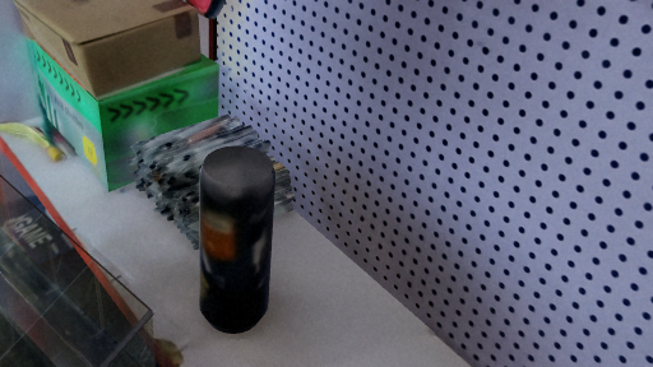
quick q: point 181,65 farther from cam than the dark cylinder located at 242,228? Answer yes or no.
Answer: Yes.
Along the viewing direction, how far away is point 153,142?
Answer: 0.797 m.
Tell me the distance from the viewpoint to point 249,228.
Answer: 0.580 m.
